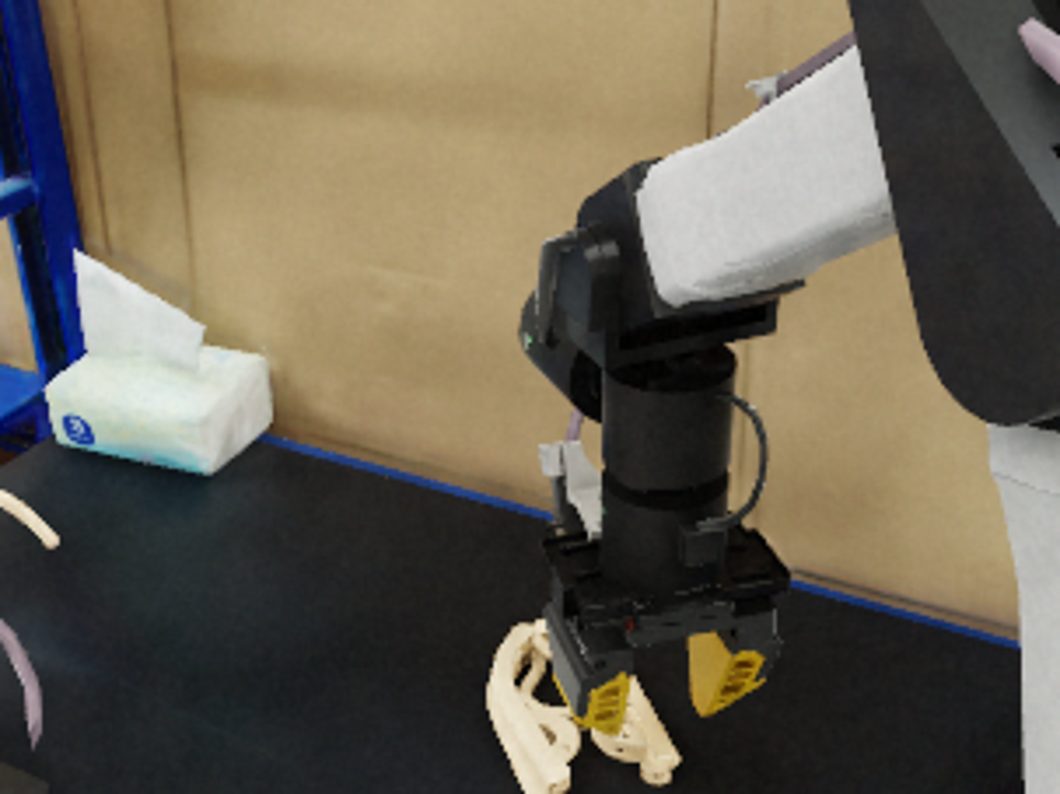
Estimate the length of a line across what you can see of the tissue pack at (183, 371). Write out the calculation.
Actual span: about 13.6 cm
Edge pixels: (88, 351), (269, 390)
Apparent span = sqrt((269 - 88)^2 + (390 - 351)^2) = 185 px
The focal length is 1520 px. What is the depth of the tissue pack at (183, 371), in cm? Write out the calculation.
Depth = focal length * actual span / apparent span = 1520 * 13.6 / 185 = 111.7 cm
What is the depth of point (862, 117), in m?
0.440
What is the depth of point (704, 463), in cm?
65.2
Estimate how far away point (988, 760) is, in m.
0.771
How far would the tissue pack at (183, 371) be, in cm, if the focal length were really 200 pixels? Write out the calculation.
Depth = focal length * actual span / apparent span = 200 * 13.6 / 185 = 14.7 cm
